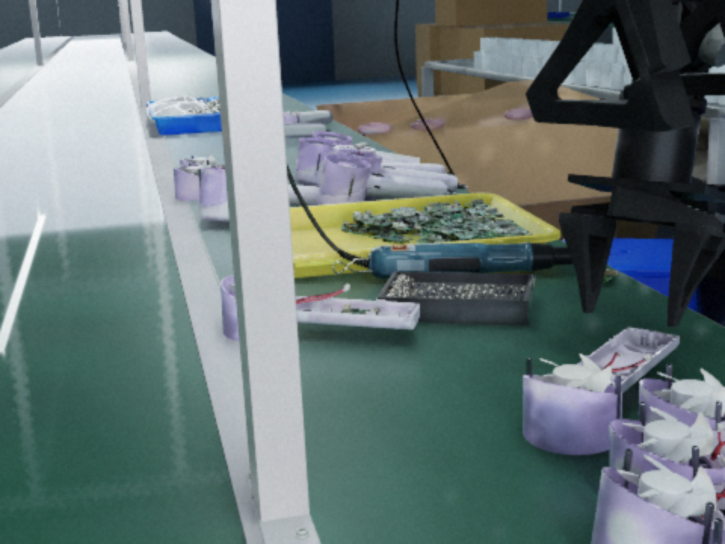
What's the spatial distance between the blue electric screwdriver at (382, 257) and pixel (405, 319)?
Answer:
about 0.184 metres
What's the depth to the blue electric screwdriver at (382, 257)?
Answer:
about 1.004 metres
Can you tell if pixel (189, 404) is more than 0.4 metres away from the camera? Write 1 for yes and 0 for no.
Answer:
1
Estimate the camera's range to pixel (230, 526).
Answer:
about 0.569 metres
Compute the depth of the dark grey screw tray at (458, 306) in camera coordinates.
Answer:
about 0.881 metres
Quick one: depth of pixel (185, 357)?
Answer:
about 0.841 metres
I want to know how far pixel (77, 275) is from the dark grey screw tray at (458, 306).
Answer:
about 0.463 metres
